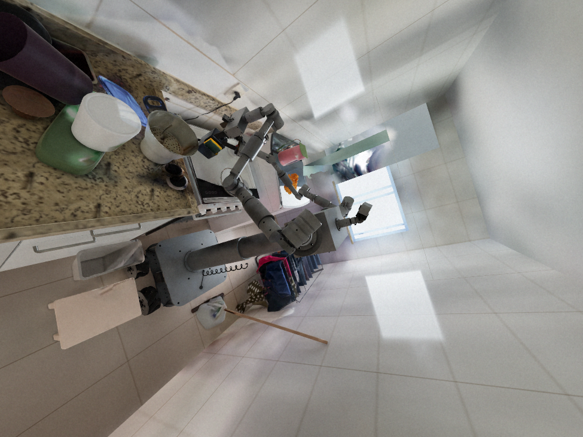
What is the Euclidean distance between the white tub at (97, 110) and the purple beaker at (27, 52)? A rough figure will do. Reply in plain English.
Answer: The segment joining the white tub at (97, 110) and the purple beaker at (27, 52) has a length of 14 cm.
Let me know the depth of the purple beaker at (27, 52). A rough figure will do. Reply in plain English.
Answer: The distance from the camera to the purple beaker at (27, 52) is 43 cm.
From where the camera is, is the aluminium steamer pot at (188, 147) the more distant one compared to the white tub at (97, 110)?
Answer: Yes.
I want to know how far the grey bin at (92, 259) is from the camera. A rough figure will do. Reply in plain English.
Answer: The scene depth at the grey bin at (92, 259) is 123 cm.
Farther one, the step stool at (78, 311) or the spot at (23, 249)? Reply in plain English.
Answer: When the step stool at (78, 311) and the spot at (23, 249) are compared by camera distance, the farther is the step stool at (78, 311).
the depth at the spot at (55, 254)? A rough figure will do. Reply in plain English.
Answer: In this image, the depth of the spot at (55, 254) is roughly 88 cm.
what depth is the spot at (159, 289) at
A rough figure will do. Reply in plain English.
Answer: The range from the camera to the spot at (159, 289) is 136 cm.
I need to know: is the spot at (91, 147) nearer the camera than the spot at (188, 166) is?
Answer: Yes.
